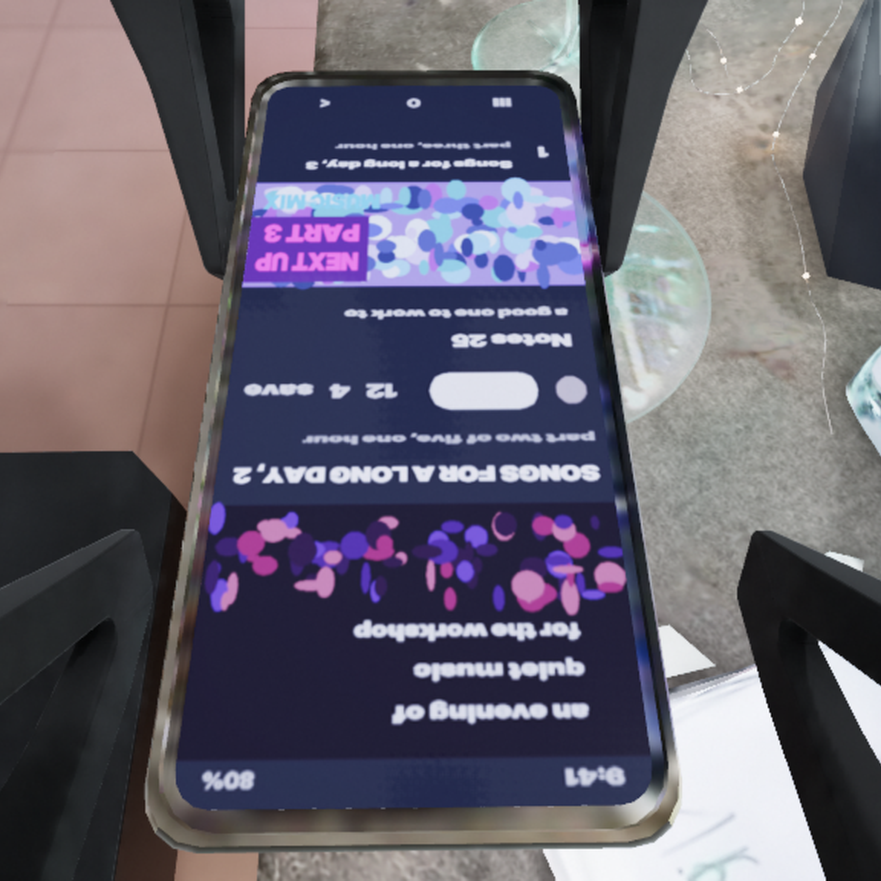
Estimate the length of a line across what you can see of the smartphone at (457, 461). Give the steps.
Physical size: about 7.2 cm
Edge pixels: (194, 461), (633, 461)
Size in the image = 633 - 194 = 439 px
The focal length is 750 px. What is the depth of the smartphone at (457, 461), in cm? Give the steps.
Distance from the camera = focal length * physical size / size in the image = 750 * 7.2 / 439 = 12.3 cm
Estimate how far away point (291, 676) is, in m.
0.11
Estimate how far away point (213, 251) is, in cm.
13.8
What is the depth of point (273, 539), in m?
0.12
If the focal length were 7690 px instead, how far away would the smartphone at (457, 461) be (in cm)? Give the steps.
Distance from the camera = focal length * physical size / size in the image = 7690 * 7.2 / 439 = 126.1 cm
